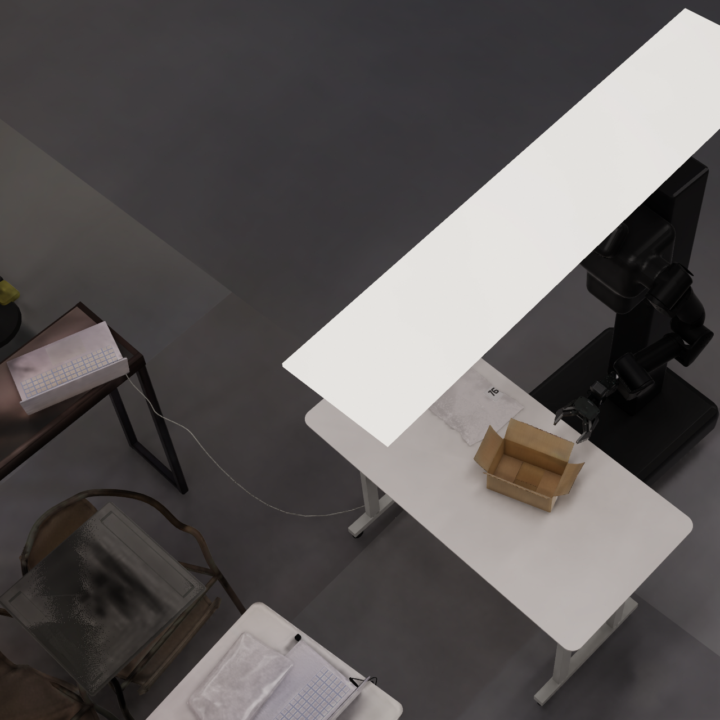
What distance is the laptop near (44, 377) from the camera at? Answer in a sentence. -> The z-distance from the camera to the laptop near (44, 377) is 438 cm.
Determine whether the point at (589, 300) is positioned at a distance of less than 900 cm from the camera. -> Yes.
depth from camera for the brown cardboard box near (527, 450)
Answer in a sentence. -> Along the camera's viewing axis, the brown cardboard box near (527, 450) is 417 cm out.
